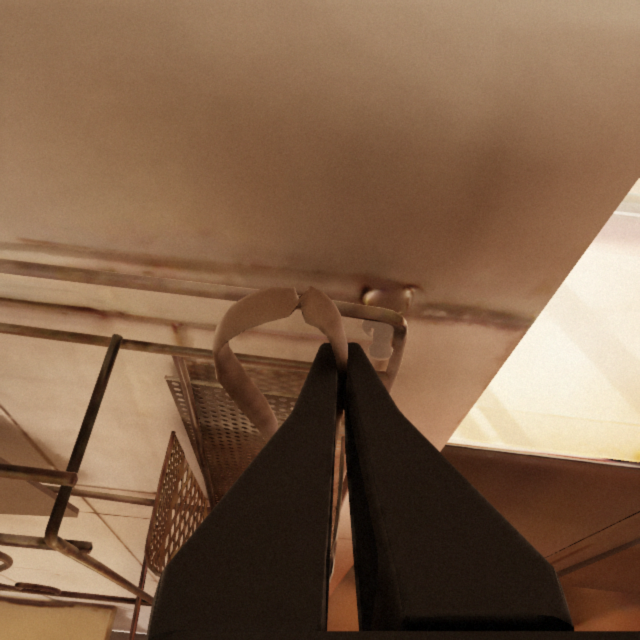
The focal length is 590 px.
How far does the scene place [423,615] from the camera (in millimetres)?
65

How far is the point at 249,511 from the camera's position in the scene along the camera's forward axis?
3.13 inches

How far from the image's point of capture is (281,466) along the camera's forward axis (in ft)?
0.293

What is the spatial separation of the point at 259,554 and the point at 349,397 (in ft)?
0.173

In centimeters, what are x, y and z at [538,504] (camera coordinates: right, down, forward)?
(37.1, 31.4, 99.9)

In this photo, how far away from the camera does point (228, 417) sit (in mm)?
234

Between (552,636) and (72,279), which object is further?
(72,279)

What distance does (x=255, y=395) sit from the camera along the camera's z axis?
0.481ft

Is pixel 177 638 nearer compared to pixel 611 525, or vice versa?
pixel 177 638

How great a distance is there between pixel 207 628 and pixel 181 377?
144 millimetres

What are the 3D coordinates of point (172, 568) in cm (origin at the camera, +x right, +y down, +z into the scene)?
(-1.8, 3.0, 7.0)

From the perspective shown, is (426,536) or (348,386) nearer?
(426,536)

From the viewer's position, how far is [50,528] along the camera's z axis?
156mm

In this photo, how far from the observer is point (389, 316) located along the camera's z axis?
16.1 centimetres

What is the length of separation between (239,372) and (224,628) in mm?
79

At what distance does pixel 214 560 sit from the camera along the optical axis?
0.071 meters

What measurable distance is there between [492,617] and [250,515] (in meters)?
0.032
